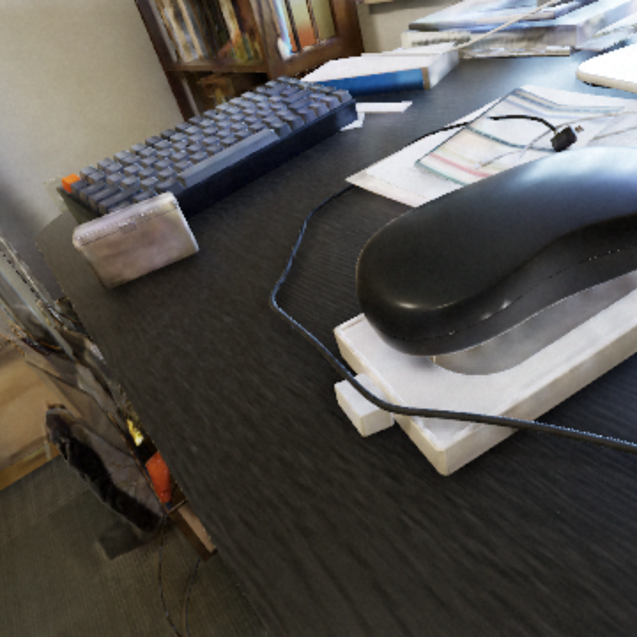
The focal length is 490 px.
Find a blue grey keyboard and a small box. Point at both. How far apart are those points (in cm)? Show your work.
Blue grey keyboard: at (191, 176), depth ≈ 45.2 cm
Small box: at (138, 234), depth ≈ 37.0 cm
Difference in the image plane ≈ 7.0 cm
Depth difference = 45.2 − 37.0 = 8.2 cm
Distance = √(difference in the image plane² + depth difference²) = √(7.0² + 8.2²) = 10.8 cm
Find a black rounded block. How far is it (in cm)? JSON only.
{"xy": [483, 289], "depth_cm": 19.1}
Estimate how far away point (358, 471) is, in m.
0.201
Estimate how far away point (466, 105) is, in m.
0.521
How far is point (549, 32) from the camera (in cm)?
55.7
